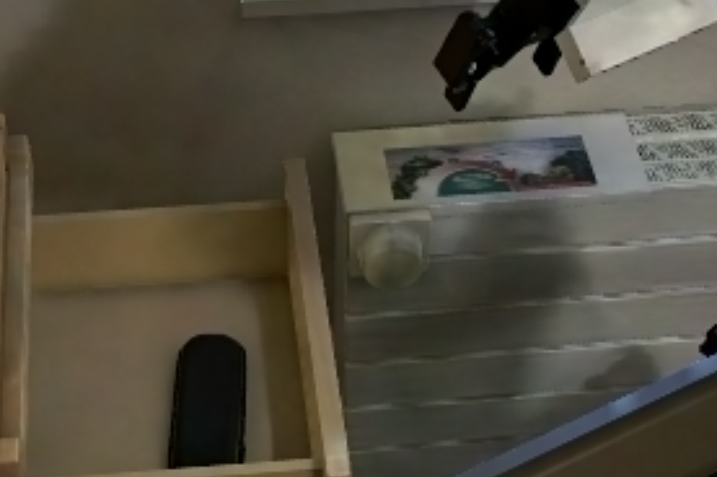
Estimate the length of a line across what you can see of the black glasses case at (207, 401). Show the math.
True size: about 6.4 cm
Edges: (174, 401), (245, 401)
Apparent size = 245 - 174 = 71 px
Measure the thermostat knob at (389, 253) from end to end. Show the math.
True size: about 6.6 cm
Edges: (389, 222), (389, 289)
Apparent size = 289 - 222 = 67 px
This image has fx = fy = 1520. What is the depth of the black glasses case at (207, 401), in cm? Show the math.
Distance from the camera = focal length * true size / apparent size = 1520 * 6.4 / 71 = 137.0 cm
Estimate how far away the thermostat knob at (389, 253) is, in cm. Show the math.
Distance from the camera = focal length * true size / apparent size = 1520 * 6.6 / 67 = 149.7 cm
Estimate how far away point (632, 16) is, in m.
1.072
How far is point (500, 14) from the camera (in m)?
1.144
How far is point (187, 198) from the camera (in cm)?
160.7
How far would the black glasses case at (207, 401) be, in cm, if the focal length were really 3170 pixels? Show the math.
Distance from the camera = focal length * true size / apparent size = 3170 * 6.4 / 71 = 285.7 cm
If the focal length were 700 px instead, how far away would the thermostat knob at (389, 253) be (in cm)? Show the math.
Distance from the camera = focal length * true size / apparent size = 700 * 6.6 / 67 = 69.0 cm
